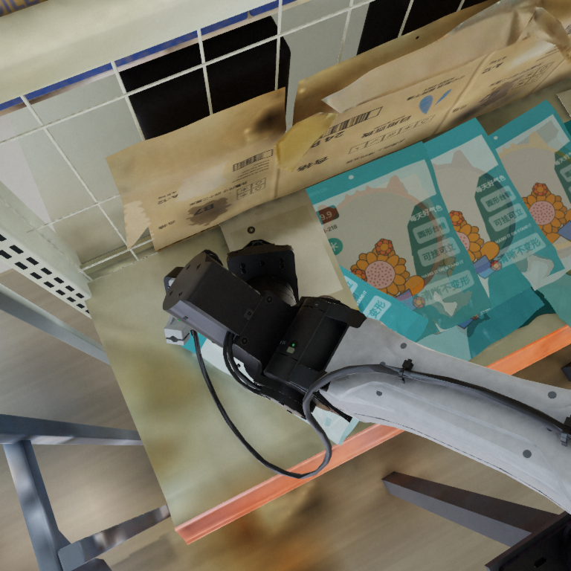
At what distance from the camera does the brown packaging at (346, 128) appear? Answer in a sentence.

The depth is 54.8 centimetres.

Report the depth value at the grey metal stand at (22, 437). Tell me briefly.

Around 56.1 centimetres.

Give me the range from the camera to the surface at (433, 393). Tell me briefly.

Somewhere near 31.7 centimetres.

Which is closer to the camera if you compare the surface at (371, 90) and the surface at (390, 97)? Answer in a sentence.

The surface at (371, 90) is closer.

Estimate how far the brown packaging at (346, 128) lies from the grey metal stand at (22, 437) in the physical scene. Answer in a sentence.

It comes to 45.5 centimetres.

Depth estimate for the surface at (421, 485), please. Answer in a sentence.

The surface at (421, 485) sits about 118.0 centimetres away.

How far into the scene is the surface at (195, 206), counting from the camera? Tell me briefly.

About 57.3 centimetres.

